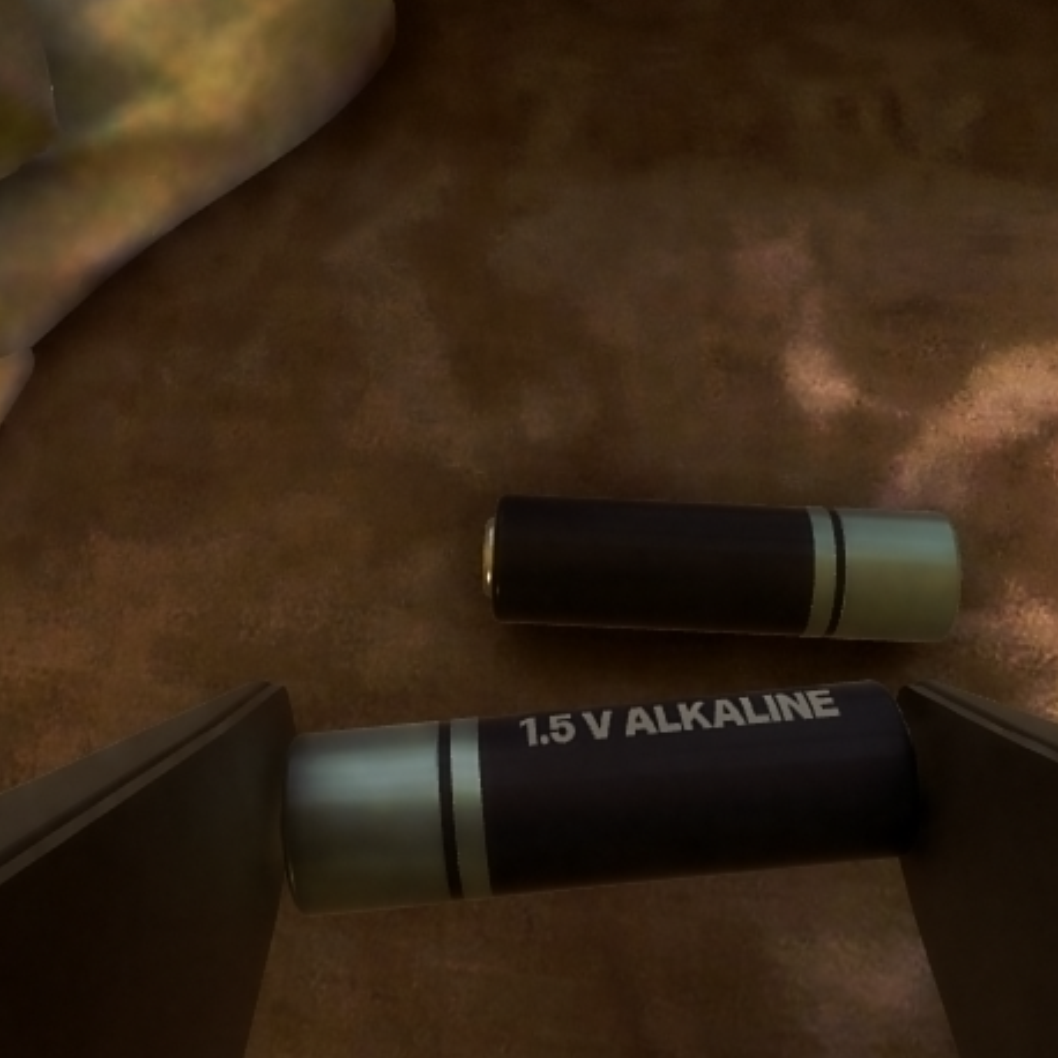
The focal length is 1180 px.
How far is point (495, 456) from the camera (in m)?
0.14
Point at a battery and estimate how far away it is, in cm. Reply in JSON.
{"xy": [340, 858], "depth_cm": 8.8}
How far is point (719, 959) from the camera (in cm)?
12.7
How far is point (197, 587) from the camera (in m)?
0.14
